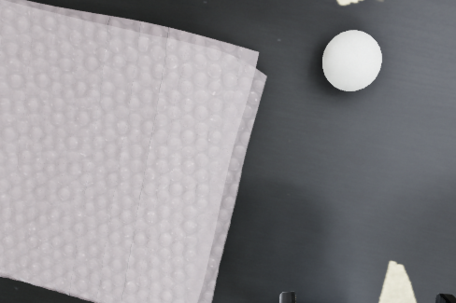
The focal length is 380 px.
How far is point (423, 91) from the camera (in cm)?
27.3
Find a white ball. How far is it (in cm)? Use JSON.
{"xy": [339, 59], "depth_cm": 23.8}
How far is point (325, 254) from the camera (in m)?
0.299
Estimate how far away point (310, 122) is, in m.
0.282
